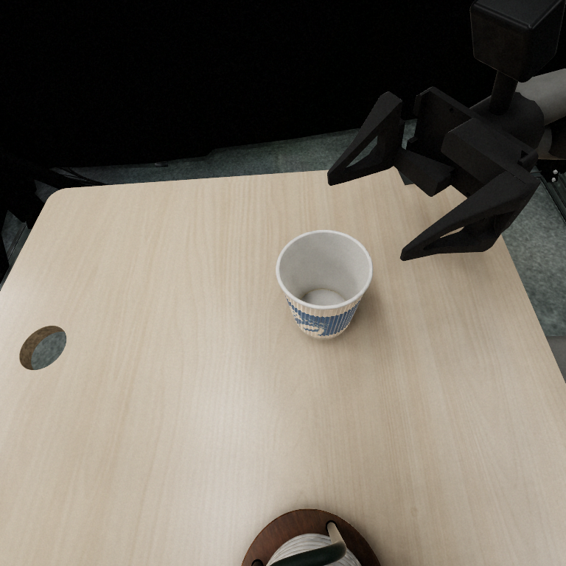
Measured point to point, the black wire cup holder located at (x=331, y=554) and pixel (x=93, y=202) are 0.495 meters apart.
From the viewpoint of this photo, the black wire cup holder located at (x=331, y=554) is 0.150 meters away.
Along the camera's viewing axis, pixel (x=93, y=202) is 0.474 meters out.
Of pixel (x=536, y=206) and pixel (x=402, y=200), the one nearer the lens is pixel (x=402, y=200).
Pixel (x=106, y=155) appears at a camera distance of 1.429 meters.
The distance from pixel (x=505, y=477) to pixel (x=441, y=35) is 1.434 meters.
